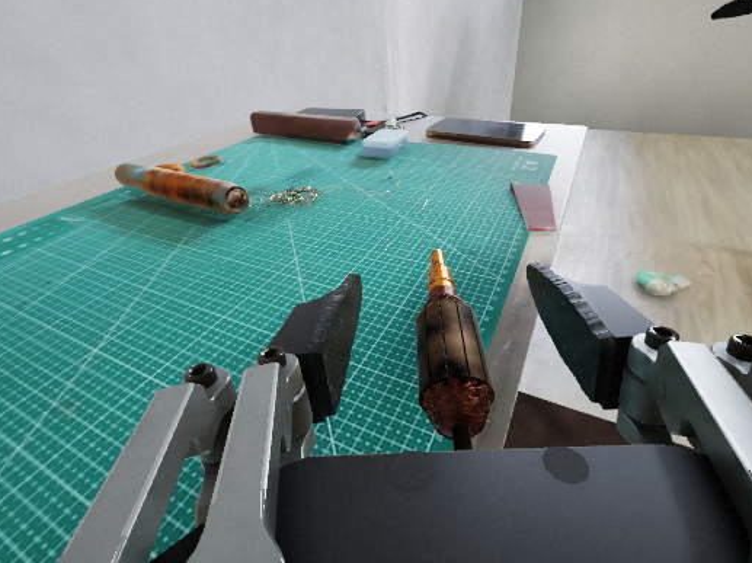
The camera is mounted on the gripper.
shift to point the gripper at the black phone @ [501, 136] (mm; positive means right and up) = (105, 51)
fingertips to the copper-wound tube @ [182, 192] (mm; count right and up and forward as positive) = (-235, 0, 213)
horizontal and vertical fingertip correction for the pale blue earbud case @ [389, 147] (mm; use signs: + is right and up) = (-43, 37)
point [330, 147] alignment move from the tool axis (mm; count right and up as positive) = (-129, 35)
